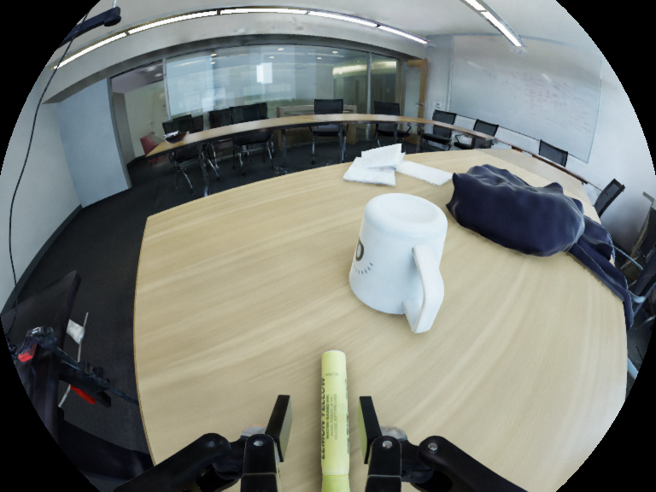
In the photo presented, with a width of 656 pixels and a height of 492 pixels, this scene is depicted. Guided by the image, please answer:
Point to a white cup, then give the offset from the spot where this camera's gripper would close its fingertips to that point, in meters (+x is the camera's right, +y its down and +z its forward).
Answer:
[385, 255], offset (0.049, -0.088, 0.071)

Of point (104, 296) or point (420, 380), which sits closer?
point (420, 380)

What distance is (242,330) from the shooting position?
0.194 meters

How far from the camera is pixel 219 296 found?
226 millimetres

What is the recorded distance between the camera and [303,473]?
0.320ft

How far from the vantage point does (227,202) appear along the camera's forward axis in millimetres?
419

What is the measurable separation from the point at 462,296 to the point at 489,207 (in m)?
0.180

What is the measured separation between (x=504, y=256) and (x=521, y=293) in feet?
0.256

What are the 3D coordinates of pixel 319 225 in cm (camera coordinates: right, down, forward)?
(-1.3, -3.0, 34.3)

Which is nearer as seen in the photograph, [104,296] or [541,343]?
[541,343]

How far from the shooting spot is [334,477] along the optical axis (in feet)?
0.283

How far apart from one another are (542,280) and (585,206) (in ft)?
2.896

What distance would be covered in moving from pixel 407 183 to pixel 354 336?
1.360 feet

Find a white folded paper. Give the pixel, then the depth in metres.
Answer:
(371,158), 0.576 metres

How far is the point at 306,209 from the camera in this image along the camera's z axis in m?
0.386

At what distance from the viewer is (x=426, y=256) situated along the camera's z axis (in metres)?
0.166

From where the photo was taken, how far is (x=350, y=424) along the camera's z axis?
0.422 ft

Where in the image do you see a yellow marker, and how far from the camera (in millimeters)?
(334,450), 101 millimeters

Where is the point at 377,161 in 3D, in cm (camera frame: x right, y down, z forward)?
(12.6, -21.9, 55.9)

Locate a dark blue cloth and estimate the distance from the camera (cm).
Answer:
(534, 218), 26.8 cm

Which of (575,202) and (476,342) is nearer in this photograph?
(476,342)
